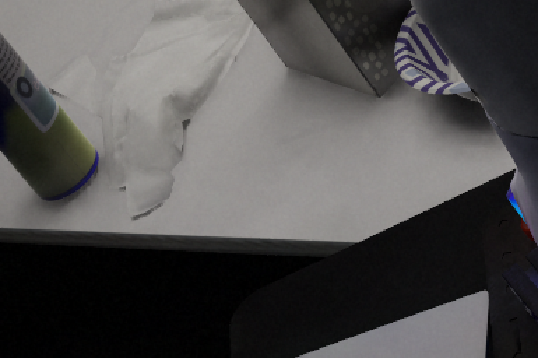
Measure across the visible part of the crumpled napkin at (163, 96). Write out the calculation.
Real span ≈ 12.8 cm
Endpoints: (103, 142), (250, 31)
Apparent span = sqrt((250 - 103)^2 + (142 - 31)^2) = 184 px
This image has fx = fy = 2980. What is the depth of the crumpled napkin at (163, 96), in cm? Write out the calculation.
Distance from the camera = focal length * real span / apparent span = 2980 * 12.8 / 184 = 207.3 cm
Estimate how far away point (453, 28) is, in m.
1.230
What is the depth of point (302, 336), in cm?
156.1
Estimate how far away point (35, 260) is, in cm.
335.0
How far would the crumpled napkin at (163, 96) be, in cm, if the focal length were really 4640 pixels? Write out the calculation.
Distance from the camera = focal length * real span / apparent span = 4640 * 12.8 / 184 = 322.8 cm
